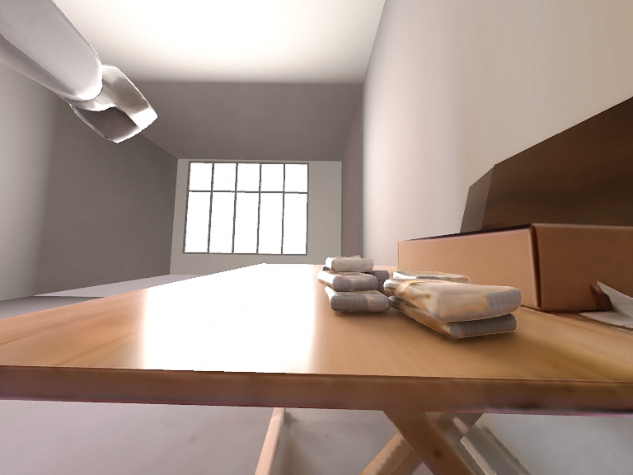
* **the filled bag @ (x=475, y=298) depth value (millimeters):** 128
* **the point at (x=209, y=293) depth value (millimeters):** 256
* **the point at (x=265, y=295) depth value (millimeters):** 247
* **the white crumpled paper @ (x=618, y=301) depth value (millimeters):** 172
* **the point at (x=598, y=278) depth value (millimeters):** 196
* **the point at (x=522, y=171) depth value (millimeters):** 472
